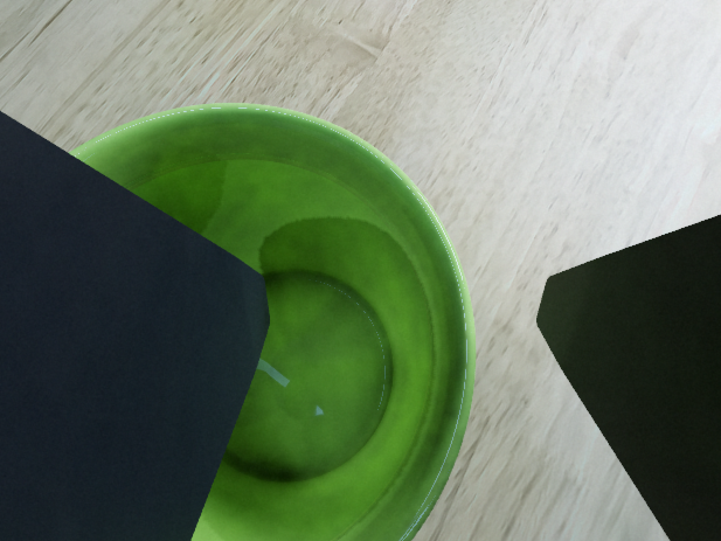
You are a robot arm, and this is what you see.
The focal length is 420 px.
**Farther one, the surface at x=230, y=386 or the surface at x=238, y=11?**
The surface at x=238, y=11

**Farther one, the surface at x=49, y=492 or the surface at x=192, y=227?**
The surface at x=192, y=227

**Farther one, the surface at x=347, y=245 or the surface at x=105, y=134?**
The surface at x=347, y=245

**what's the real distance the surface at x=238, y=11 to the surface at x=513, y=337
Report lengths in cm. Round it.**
20 cm

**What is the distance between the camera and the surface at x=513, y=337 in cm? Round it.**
16 cm

